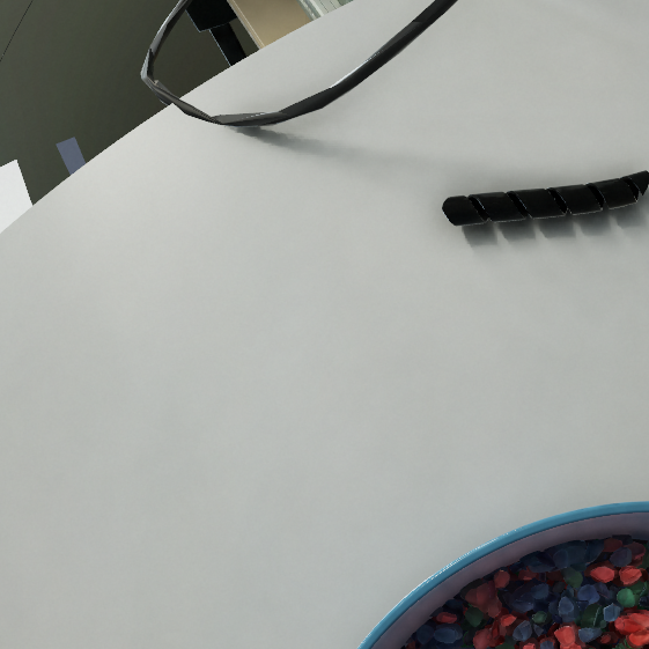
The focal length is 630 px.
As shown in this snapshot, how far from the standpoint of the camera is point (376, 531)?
21.1 cm

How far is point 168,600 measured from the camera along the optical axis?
221mm

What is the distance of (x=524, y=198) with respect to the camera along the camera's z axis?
210 mm

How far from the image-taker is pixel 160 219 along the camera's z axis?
246mm

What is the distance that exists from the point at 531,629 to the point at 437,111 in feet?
0.608

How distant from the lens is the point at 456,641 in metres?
0.162

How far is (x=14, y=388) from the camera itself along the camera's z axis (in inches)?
9.74

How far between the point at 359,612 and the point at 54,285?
0.584 feet

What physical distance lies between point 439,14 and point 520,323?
0.108 metres

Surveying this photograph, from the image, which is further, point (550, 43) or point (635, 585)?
point (550, 43)

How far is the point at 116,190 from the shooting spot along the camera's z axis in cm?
25.2

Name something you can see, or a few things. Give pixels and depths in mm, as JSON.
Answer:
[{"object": "small black strip", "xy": [621, 190], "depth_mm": 204}]

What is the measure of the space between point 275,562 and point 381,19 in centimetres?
21.8

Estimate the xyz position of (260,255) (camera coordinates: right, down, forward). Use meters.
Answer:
(-0.024, -0.026, 0.235)

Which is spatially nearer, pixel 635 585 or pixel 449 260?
pixel 635 585

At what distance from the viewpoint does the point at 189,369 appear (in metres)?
0.233

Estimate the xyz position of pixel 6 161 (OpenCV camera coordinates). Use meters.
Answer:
(-0.870, -0.463, 1.558)
